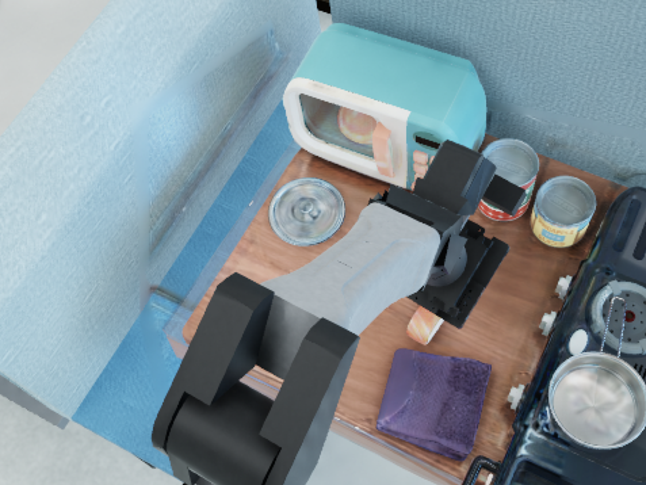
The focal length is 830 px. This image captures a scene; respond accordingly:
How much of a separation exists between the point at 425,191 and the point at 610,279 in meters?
0.305

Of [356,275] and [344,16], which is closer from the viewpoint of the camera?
[356,275]

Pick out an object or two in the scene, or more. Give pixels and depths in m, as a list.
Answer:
- silver metal pot (591, 411): 0.840 m
- silver pot lid (302, 206): 1.023 m
- purple cloth (439, 398): 0.900 m
- teal toy microwave (371, 104): 0.914 m

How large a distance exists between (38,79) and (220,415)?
842 millimetres

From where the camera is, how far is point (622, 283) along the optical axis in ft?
2.963

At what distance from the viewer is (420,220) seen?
66.5 centimetres

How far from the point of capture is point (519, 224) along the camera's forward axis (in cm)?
100.0

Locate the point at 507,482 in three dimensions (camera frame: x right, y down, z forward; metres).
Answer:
(0.184, 0.240, 0.826)

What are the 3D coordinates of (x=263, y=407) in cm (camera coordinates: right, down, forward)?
(-3.6, 10.0, 50.8)

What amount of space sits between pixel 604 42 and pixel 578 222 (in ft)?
0.664

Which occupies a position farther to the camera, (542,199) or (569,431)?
(542,199)

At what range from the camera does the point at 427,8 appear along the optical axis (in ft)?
3.036

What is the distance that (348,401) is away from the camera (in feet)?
3.031

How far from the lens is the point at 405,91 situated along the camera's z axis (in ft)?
3.005

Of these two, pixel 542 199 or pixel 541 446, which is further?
pixel 542 199

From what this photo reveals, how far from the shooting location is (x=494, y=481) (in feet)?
2.741

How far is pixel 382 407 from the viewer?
90.3cm

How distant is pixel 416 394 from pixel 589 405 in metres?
0.181
